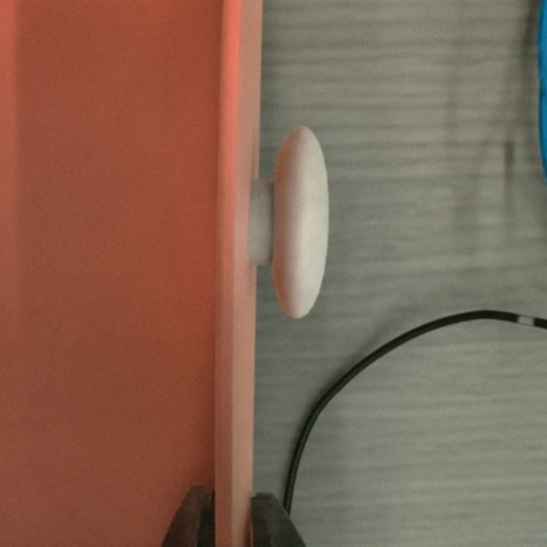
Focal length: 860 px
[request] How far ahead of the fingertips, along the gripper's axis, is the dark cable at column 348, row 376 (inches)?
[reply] 1.4 in.
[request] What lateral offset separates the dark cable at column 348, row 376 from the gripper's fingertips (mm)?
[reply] Right 20 mm.
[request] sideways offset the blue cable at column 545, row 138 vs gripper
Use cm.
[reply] Right 5.3 cm.
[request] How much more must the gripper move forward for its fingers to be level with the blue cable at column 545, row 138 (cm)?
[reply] 5.7 cm.
